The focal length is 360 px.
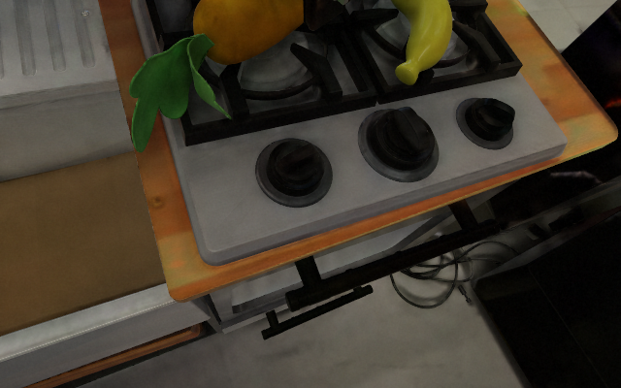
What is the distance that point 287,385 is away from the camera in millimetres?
699

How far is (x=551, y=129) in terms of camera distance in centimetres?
28.8

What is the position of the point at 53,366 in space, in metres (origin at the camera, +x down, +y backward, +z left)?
(0.124, -0.257, 0.185)

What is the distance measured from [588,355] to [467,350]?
0.731ft

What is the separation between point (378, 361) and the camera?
0.747 metres

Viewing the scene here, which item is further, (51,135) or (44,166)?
(44,166)

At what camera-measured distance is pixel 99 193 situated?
307mm

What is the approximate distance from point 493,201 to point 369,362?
1.746ft

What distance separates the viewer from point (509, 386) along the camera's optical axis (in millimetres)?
775

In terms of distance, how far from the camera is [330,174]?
0.231m

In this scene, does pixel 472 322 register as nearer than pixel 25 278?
No

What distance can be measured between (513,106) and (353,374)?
2.053 feet

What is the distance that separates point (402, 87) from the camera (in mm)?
261

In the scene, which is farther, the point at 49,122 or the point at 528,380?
the point at 528,380

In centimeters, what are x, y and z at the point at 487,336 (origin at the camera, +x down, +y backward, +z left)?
(32.4, -81.2, -40.3)

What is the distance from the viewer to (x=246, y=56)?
21.9 centimetres

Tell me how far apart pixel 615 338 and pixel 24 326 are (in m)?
0.881
